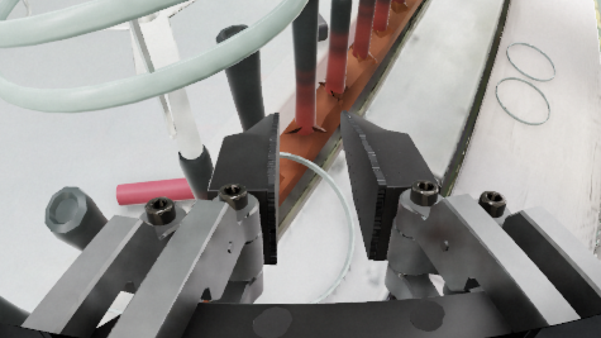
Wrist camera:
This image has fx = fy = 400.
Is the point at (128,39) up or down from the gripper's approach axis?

In the tool frame, the vertical direction toward the point at (128,39) is down.

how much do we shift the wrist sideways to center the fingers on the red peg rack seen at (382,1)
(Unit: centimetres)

Roughly 8.4 cm right for the red peg rack seen at (382,1).

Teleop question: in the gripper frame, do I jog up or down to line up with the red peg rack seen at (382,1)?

In the end effector's frame, the vertical direction toward the red peg rack seen at (382,1) is up.

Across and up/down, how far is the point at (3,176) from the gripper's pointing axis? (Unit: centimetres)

In the end effector's frame, pointing the fingers straight at the point at (3,176) calls for a shift of 27.4 cm left and 11.4 cm down.

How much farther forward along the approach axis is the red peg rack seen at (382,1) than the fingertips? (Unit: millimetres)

Approx. 252 mm.

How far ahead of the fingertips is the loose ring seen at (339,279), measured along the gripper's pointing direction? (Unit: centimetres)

7.0 cm from the fingertips.

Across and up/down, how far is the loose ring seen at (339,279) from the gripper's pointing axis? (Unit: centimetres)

The in-plane displacement from the gripper axis to the loose ring seen at (339,279) amounts to 3.2 cm right and 14.5 cm down.

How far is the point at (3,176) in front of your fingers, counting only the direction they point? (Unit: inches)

5.6 in or so.

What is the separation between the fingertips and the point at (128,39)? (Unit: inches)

Around 14.1 in to the point at (128,39).

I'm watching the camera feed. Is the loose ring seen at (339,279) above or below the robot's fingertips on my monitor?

In the photo, the loose ring seen at (339,279) is below the robot's fingertips.

